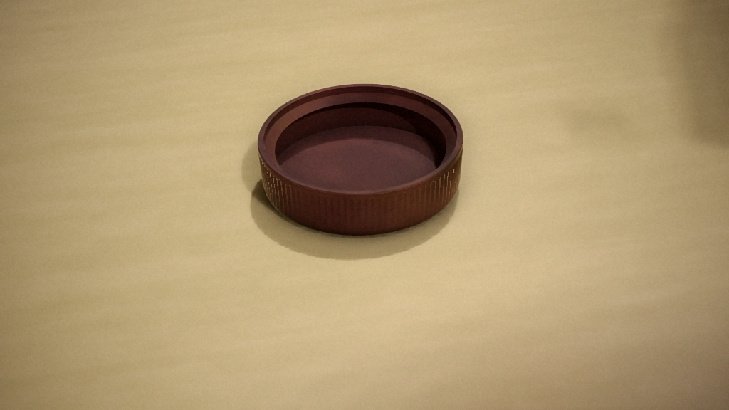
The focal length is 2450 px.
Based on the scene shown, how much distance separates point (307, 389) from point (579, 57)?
12.9 cm

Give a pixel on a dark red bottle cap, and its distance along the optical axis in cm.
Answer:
(378,175), 50.1 cm

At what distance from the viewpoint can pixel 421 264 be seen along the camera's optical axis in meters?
0.478

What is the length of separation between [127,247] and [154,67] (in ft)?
0.228

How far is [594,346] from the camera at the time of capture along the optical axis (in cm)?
45.4

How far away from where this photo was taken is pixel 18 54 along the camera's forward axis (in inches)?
21.61

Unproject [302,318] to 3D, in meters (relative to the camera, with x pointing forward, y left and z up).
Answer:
(0.464, 0.012, -0.022)

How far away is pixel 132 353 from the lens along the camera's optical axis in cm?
45.7

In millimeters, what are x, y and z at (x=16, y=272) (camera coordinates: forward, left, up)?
(479, 68, -13)

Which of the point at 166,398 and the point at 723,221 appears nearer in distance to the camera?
the point at 166,398

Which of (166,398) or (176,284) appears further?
(176,284)

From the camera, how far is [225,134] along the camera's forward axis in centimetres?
51.9

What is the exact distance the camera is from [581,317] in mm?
462

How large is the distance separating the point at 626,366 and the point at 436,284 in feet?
0.143

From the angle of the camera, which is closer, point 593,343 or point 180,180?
point 593,343

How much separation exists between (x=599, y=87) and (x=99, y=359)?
0.136m

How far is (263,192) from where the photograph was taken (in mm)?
500

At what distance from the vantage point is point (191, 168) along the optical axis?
1.668ft
